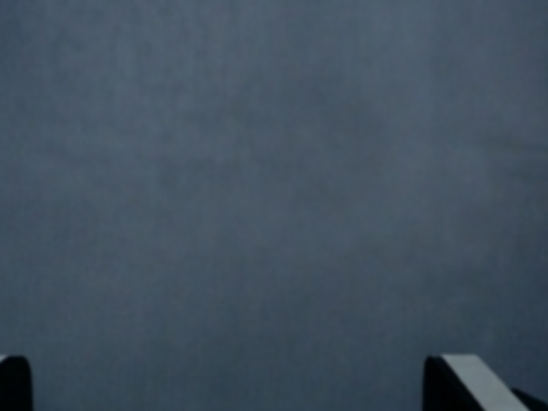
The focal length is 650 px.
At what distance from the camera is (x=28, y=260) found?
0.34 meters

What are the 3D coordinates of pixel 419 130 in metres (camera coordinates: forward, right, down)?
(0.365, 0.082, -0.043)

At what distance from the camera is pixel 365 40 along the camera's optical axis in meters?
0.36

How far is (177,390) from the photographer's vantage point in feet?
1.16

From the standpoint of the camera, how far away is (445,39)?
0.37 meters

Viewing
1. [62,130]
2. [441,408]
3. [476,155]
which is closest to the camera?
[441,408]

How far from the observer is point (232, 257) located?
356mm

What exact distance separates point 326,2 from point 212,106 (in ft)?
0.28

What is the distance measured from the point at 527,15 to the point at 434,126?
0.276ft

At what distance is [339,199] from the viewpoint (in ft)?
1.19

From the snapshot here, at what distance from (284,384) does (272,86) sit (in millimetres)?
166

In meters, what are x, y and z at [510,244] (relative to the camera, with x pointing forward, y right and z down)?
(0.371, 0.137, 0.023)

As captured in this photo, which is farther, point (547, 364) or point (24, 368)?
point (547, 364)

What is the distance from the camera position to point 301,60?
14.09 inches

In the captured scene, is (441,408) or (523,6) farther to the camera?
(523,6)

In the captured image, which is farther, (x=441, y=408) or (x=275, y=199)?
(x=275, y=199)

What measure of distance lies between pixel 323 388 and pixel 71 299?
0.15 meters

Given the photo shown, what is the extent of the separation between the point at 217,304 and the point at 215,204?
0.06 metres

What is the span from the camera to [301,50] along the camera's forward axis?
358 millimetres

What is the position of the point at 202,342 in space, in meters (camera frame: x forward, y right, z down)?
(0.355, -0.039, 0.076)

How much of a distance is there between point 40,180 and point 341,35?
0.18 m

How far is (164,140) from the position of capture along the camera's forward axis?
0.35 metres

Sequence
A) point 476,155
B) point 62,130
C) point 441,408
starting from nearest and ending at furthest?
1. point 441,408
2. point 62,130
3. point 476,155
